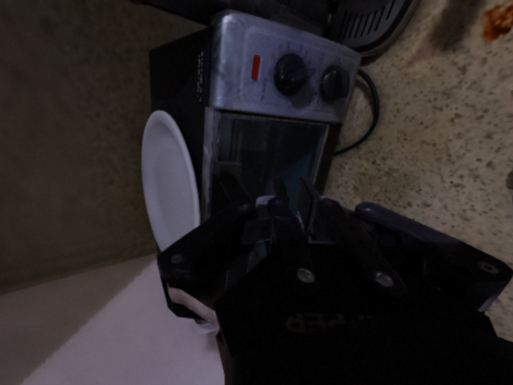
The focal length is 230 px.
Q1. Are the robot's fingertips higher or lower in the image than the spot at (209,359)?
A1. The robot's fingertips are higher in the image.

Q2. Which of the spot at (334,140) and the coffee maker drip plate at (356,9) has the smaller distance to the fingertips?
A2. The spot at (334,140) is nearest.

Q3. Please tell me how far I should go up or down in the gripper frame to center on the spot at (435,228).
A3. A correction of 8.0 centimeters down.

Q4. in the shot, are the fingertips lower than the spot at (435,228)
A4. No.

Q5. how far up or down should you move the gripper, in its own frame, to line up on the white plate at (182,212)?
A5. Go 9.0 centimeters down.

